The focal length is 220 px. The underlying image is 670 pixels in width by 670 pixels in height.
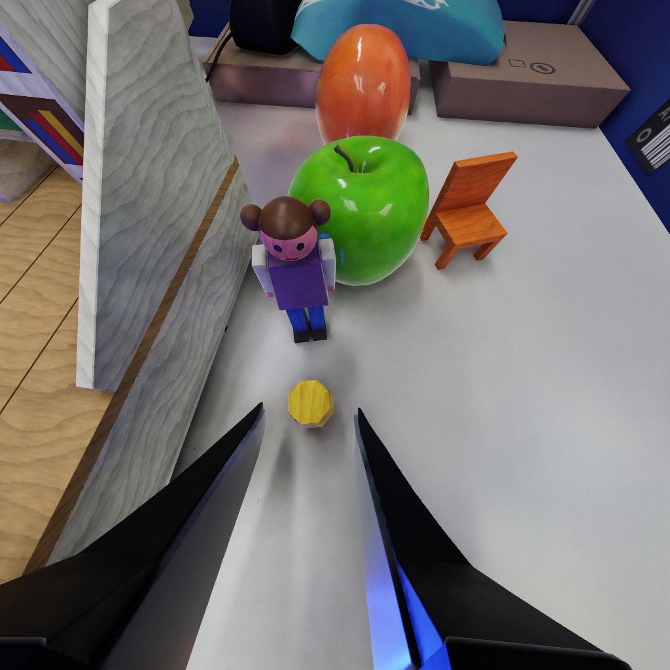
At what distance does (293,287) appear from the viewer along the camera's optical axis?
0.092 meters

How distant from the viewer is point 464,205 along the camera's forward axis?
0.155 meters

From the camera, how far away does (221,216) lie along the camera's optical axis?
125 millimetres

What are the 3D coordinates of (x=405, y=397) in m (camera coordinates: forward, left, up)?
(0.132, -0.043, -0.038)

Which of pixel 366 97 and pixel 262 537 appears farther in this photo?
pixel 366 97

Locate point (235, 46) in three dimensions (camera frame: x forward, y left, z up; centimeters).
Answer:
(23.6, 10.9, 31.4)

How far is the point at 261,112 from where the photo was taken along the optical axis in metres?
0.244

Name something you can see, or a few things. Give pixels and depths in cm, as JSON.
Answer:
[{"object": "doll", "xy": [292, 224], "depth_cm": 6.5}, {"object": "flat carton", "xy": [542, 70], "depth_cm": 22.6}, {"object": "fruit", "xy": [344, 96], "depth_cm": 14.8}, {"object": "lamp", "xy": [303, 405], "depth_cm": 9.4}, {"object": "chair", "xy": [464, 191], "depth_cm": 14.3}]

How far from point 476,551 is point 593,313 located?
176mm

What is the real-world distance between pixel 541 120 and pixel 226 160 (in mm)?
343

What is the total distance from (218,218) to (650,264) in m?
0.323

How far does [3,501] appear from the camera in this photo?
0.217 ft

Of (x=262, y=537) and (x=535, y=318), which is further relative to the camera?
(x=535, y=318)

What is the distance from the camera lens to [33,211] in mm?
110

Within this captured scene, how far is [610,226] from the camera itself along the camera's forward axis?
0.620ft

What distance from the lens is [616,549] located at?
0.352ft

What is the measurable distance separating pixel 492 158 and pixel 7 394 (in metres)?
0.252

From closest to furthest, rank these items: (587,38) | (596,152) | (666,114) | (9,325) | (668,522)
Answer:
(9,325) → (668,522) → (666,114) → (596,152) → (587,38)
